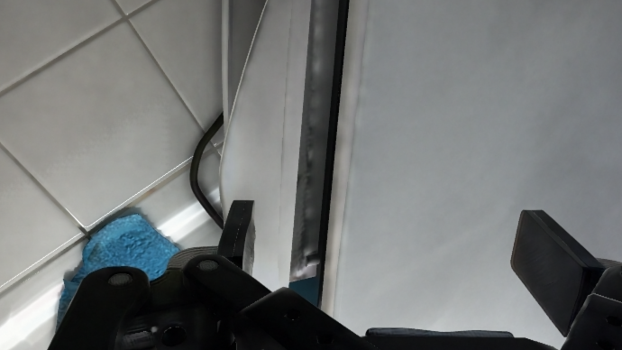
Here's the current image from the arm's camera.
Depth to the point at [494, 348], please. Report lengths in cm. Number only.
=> 10
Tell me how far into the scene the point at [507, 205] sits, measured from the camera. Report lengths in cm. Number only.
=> 24
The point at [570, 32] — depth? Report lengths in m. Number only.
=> 0.21
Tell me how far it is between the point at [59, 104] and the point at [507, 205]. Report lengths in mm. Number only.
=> 276
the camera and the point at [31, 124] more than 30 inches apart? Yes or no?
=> no
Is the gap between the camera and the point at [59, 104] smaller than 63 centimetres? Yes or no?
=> yes
